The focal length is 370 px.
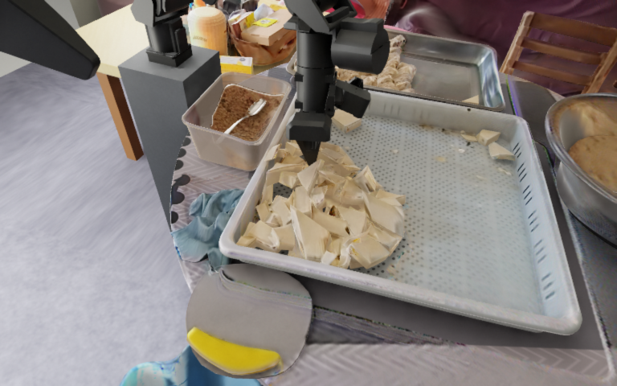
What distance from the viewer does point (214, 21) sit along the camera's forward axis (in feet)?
3.537

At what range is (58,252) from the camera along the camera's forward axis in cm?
129.9

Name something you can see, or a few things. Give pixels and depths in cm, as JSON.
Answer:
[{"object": "plastic stuffing box", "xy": [247, 154], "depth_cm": 62.9}, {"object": "grey rounded plate", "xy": [231, 327], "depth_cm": 46.2}]

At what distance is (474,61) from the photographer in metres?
1.018

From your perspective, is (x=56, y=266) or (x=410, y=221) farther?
(x=56, y=266)

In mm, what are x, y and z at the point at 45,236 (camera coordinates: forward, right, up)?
(1343, -949, -158)

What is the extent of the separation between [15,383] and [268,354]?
992 millimetres

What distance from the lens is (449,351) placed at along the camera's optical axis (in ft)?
1.514

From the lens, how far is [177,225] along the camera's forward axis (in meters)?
0.573

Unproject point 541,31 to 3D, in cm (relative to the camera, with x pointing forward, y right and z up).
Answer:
(189.3, 118.7, 81.9)

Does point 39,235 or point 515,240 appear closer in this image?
point 515,240

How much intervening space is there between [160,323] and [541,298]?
1035mm

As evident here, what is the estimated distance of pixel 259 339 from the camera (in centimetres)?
45.3

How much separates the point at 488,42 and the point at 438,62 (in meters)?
1.139

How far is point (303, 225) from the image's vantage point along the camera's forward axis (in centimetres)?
51.9

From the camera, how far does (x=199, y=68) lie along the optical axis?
2.382 ft

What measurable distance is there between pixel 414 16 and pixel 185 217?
144.8cm

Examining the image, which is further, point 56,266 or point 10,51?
point 56,266
